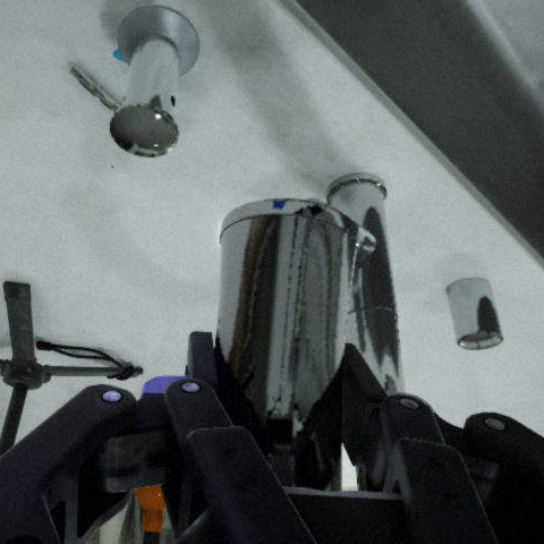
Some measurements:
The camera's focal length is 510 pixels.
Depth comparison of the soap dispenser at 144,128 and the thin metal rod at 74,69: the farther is the thin metal rod.
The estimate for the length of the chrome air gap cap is 7.4 cm.
